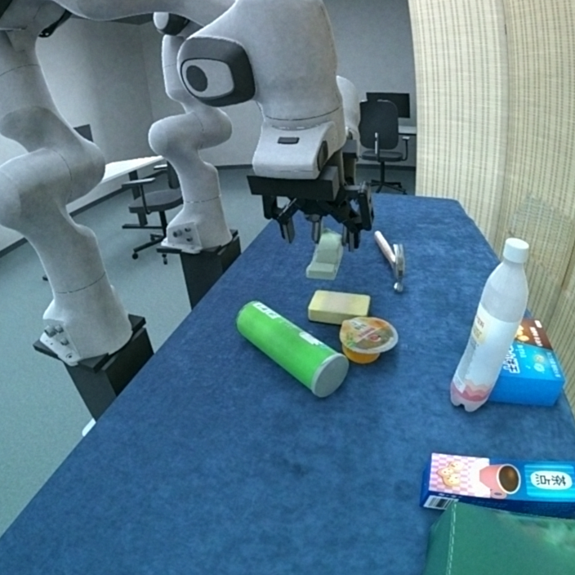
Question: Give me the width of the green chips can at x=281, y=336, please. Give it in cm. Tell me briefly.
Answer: Maybe 6.4 centimetres.

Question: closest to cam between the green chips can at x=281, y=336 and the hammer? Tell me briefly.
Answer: The closer one is the green chips can.

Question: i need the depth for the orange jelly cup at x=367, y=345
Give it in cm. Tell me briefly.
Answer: Around 52.9 centimetres.

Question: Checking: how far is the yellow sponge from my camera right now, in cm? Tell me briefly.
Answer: Roughly 67.1 centimetres from the viewpoint.

